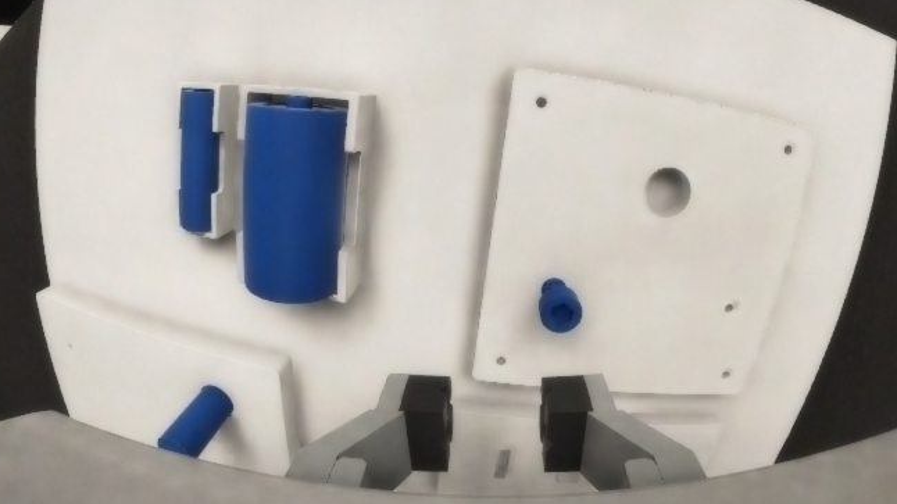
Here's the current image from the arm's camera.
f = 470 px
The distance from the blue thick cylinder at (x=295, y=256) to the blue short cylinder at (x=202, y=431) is 8.8cm.
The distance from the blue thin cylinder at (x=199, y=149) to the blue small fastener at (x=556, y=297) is 12.7cm.
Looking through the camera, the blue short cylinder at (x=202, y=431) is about 14.0cm away.
